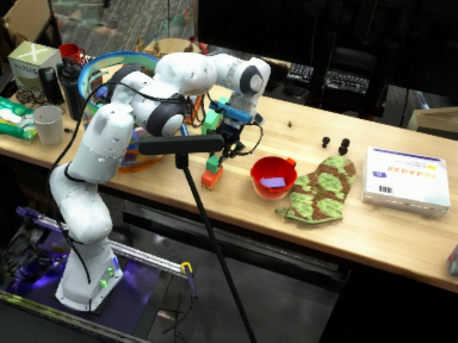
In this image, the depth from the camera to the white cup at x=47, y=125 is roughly 1.67 metres.
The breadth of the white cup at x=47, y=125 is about 0.09 metres.
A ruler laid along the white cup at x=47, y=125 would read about 0.15 metres.
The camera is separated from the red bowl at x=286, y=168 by 1.59 metres.
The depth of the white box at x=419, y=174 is 1.55 metres.
